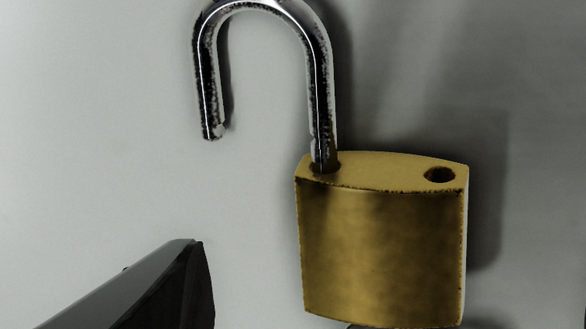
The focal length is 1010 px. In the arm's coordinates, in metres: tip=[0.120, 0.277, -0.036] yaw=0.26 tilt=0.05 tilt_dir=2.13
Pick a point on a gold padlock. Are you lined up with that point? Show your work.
Gold padlock: at (355, 264)
Spot straight below the gripper: (399, 223)
Gap right in the picture ~ -0.006 m
Gap up in the picture ~ -0.008 m
Picture right, in the arm's axes = (cos(yaw), sin(yaw)) = (cos(0.26), sin(0.26)) = (0.966, 0.257)
Picture up, in the arm's axes = (-sin(yaw), cos(yaw)) = (-0.257, 0.966)
Move = gap right * picture right + gap up * picture up = -0.006 * (0.966, 0.257) + (-0.008) * (-0.257, 0.966) = (-0.004, -0.009) m
Goal = tip + move = (0.120, 0.277) + (-0.004, -0.009) = (0.116, 0.268) m
Distance to move = sqrt((-0.004)**2 + (-0.009)**2) = 0.010 m
Lined up (within 0.02 m)? 0.010 < 0.02, so yes
